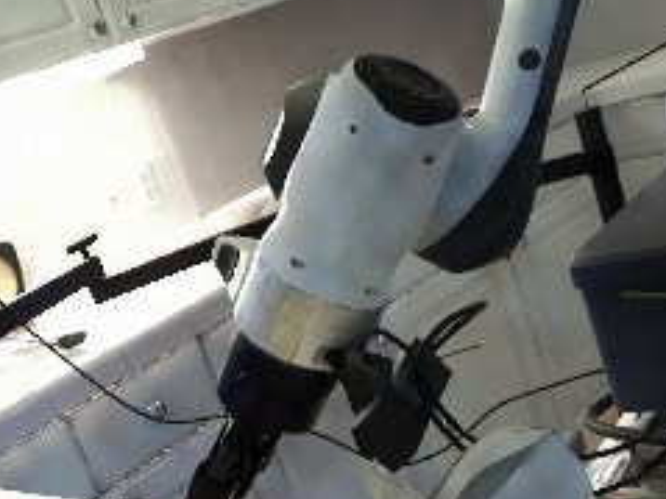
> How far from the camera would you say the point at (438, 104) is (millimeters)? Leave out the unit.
607
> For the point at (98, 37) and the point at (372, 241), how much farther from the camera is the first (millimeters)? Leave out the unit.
1514
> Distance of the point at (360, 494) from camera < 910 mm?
No
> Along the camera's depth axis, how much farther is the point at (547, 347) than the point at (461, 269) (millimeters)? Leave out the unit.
1906
